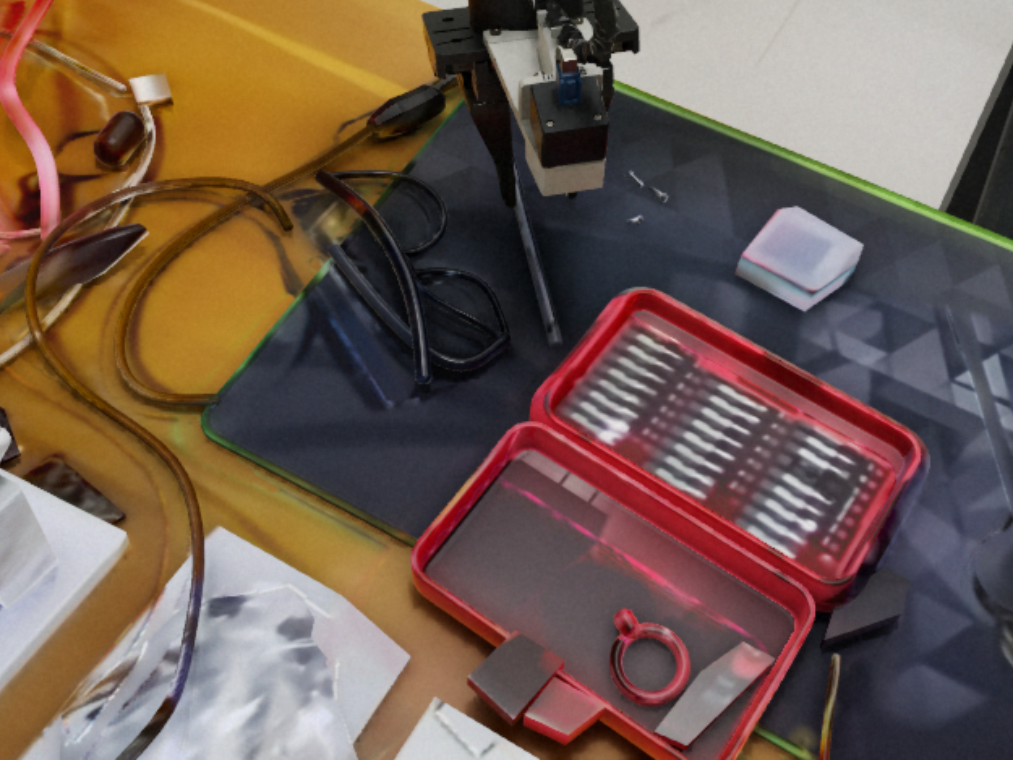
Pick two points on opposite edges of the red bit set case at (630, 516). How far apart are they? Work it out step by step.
Real size ≈ 16.2 cm
Opposite edges: (512, 427), (800, 644)
Apparent size = √((800 - 512)² + (644 - 427)²) = 361 px
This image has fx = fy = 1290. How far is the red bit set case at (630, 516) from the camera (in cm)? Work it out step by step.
Depth = focal length · real size / apparent size = 1290 · 16.2 / 361 = 57.9 cm
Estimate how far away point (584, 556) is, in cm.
58.6
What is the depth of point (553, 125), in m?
0.553
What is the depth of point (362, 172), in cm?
71.8
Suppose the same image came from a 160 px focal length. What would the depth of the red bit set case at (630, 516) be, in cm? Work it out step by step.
Depth = focal length · real size / apparent size = 160 · 16.2 / 361 = 7.2 cm
